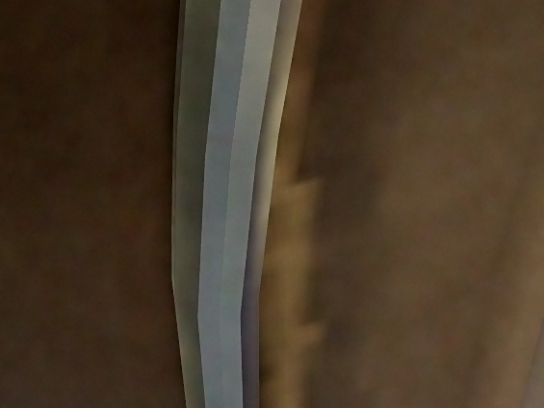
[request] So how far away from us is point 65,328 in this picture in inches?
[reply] Approximately 2.8 inches.
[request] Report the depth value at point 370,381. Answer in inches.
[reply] Approximately 3.2 inches.
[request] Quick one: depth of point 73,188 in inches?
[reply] Approximately 2.4 inches.
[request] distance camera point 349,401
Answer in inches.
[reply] Approximately 3.3 inches.
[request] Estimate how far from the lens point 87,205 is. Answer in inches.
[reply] Approximately 2.4 inches.
